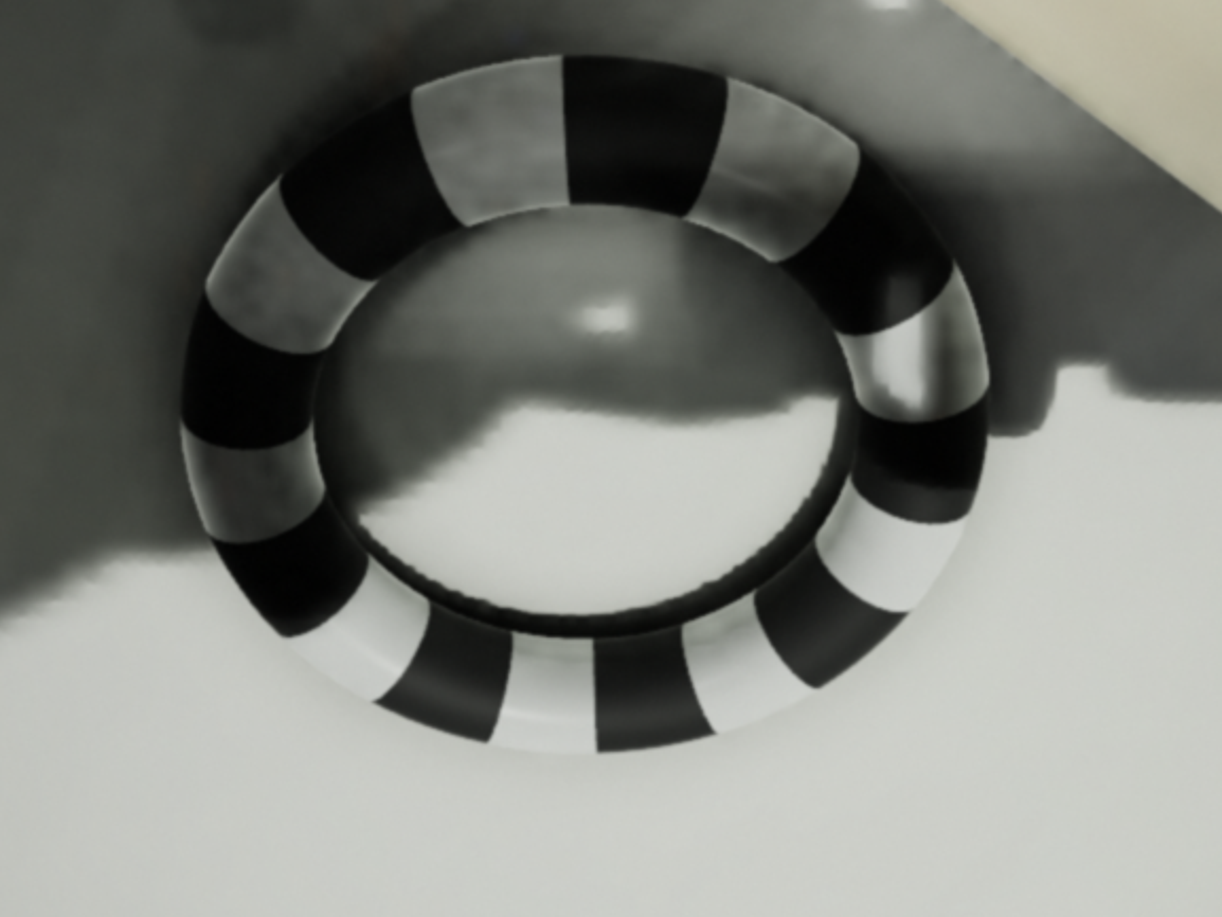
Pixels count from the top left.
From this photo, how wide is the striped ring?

58 mm

